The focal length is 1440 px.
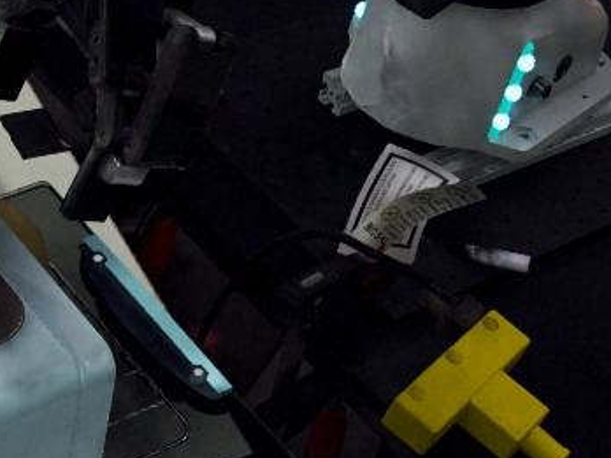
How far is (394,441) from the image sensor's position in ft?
2.933

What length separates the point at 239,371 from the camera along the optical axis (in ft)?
6.183

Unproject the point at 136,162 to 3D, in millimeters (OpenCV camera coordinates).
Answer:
(-67, -26, 563)

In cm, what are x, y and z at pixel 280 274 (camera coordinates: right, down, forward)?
(-1.7, 3.0, 96.6)

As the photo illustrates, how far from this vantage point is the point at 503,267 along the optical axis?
3.220ft

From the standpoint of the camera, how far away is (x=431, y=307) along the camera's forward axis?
90.9cm

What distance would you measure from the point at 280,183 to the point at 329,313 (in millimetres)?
118

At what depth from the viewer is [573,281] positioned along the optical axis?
1018 mm

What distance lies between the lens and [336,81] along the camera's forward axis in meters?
1.086

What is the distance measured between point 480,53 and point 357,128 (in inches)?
5.65

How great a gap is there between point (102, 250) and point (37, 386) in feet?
0.960

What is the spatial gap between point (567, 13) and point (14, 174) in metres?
0.395

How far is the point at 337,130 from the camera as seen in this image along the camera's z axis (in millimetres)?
1080

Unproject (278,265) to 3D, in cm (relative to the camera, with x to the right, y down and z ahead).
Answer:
(-1.8, 2.5, 97.2)

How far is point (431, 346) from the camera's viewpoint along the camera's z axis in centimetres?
94.1

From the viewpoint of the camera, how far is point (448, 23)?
965 mm
